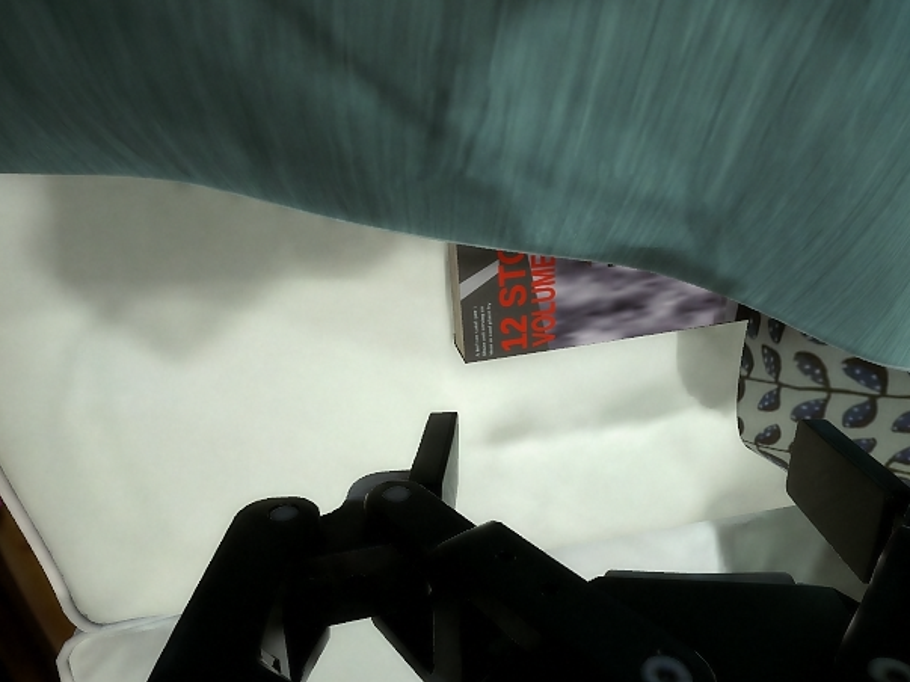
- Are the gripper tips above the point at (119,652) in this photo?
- Yes
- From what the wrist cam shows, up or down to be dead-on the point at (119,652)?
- Down
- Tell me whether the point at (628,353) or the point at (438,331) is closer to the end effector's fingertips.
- The point at (438,331)
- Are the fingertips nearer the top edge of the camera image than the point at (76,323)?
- No
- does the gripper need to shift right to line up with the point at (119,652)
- No
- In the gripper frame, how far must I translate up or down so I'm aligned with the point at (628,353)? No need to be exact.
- 4cm down
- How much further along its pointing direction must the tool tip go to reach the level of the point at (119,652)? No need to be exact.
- 14cm
